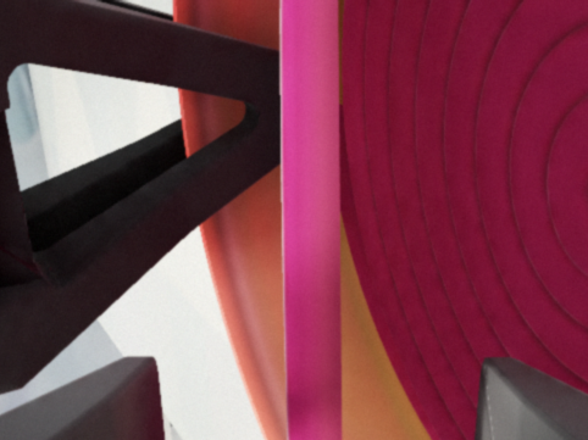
What's the move from fingertips to pixel 489,15, per gripper axis? Reply in plain English.
The move is 21 millimetres to the right, 27 millimetres up and 48 millimetres forward.

is pixel 187,10 on the gripper's right side
Nope.

How far to the left or right of where the gripper is pointing is pixel 409,337? Reply in plain English.
Best guess: 14 millimetres to the right.

how far in front of the tool tip is pixel 409,337, along the approach
Reply in plain English.
About 63 millimetres along the axis.

need the TCP aimed at pixel 187,10, camera frame up or down? Reply in plain English.
I'd say up.

Advance the TCP 80 millimetres along its approach direction: would it remain short of pixel 187,10?
Yep.

